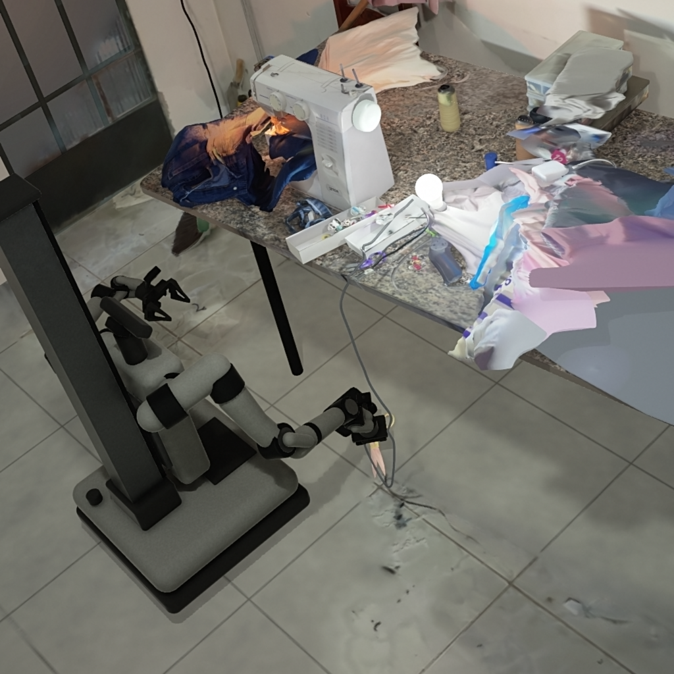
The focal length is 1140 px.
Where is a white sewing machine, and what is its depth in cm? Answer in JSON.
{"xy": [322, 107], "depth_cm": 259.1}
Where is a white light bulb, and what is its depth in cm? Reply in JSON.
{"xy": [428, 190], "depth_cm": 246.7}
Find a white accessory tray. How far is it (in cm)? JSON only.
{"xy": [314, 243], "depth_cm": 268.4}
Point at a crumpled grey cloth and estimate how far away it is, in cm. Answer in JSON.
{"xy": [588, 77], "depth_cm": 267.5}
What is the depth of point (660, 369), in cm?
216.0
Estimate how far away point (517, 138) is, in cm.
272.1
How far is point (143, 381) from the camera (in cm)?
273.3
